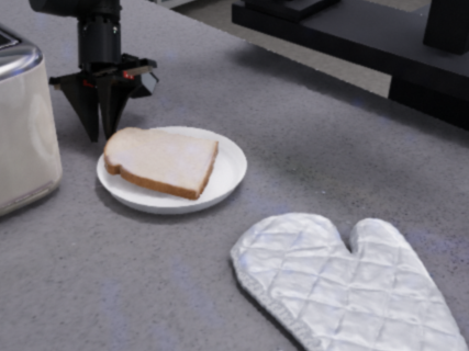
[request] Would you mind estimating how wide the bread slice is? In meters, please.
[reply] 0.140 m
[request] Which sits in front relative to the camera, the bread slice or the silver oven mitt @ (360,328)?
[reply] the silver oven mitt
